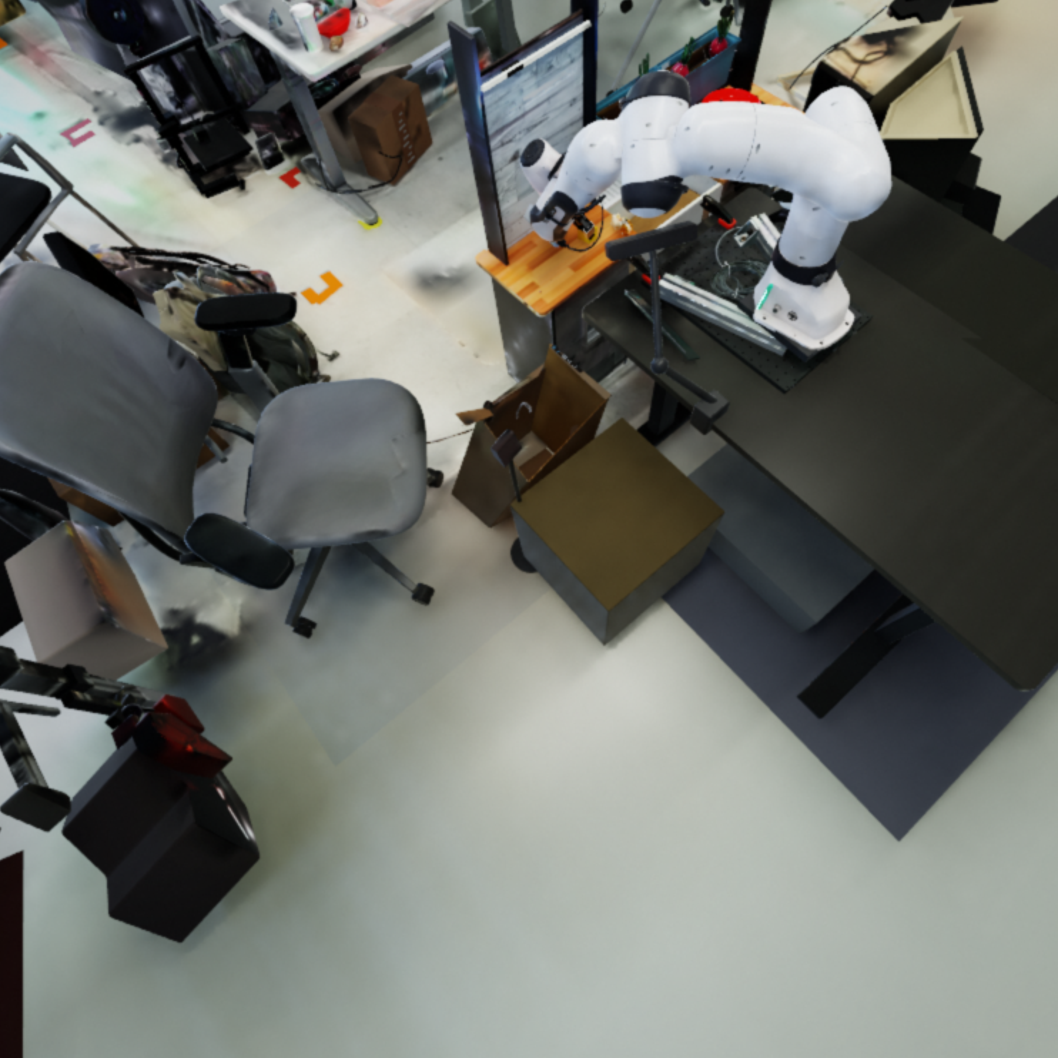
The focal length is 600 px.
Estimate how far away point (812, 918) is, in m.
1.560
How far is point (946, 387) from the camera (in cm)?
132.1
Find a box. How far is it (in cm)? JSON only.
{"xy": [626, 549], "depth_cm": 154.9}
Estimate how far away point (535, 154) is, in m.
1.377
